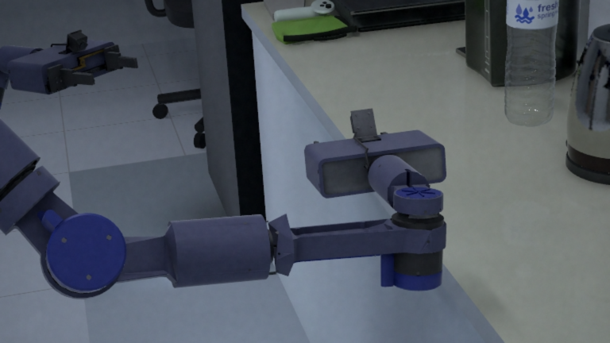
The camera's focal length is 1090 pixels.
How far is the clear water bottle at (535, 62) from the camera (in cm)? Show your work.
True size: about 8.7 cm
Edge pixels: (505, 62), (555, 63)
Size in pixels = sqrt((555 - 505)^2 + (63 - 62)^2) = 50 px
Depth = focal length * true size / size in pixels = 1090 * 8.7 / 50 = 189.7 cm
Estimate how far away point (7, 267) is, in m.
3.107
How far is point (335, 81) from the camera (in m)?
2.209
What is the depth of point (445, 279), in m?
1.499
